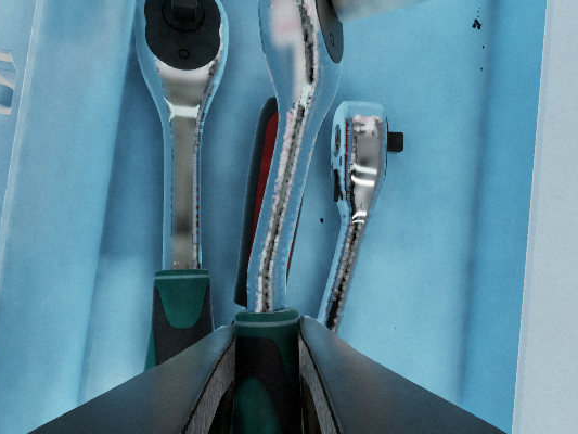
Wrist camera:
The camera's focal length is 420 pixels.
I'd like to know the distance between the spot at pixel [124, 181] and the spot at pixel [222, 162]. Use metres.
roughly 0.032 m

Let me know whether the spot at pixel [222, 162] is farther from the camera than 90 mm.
Yes.

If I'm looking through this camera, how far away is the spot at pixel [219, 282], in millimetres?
140 mm, roughly.

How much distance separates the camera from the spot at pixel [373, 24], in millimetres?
Estimated at 159 mm.

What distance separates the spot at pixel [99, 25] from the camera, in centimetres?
Close to 9.6 cm.

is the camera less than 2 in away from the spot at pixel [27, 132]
No.

